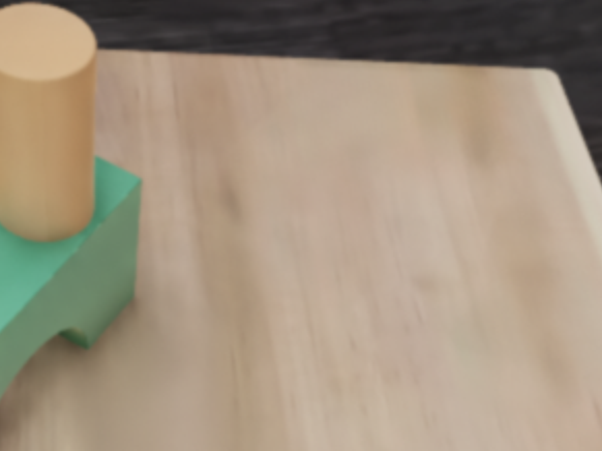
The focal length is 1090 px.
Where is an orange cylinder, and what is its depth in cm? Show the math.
Location: (38, 189)
Edges: (36, 4), (36, 242)
Span in the image = 242 - 4 = 238 px
True span ≈ 8.5 cm
Depth = focal length × true span / span in the image = 1090 × 8.5 / 238 = 38.9 cm
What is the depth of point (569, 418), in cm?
50.0
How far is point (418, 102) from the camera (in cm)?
60.7
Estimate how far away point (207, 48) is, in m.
2.081
